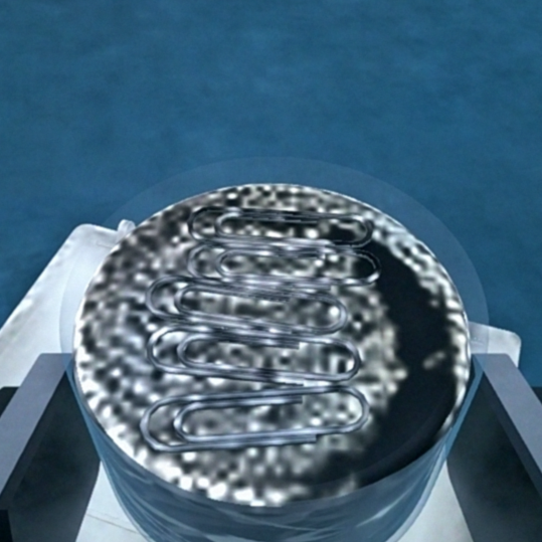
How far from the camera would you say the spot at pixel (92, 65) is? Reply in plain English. Estimated at 29.3 centimetres.
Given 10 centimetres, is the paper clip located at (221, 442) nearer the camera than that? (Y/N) Y
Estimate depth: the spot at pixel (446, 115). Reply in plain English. Roughly 27.5 centimetres.
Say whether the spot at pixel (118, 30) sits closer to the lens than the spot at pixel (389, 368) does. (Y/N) N
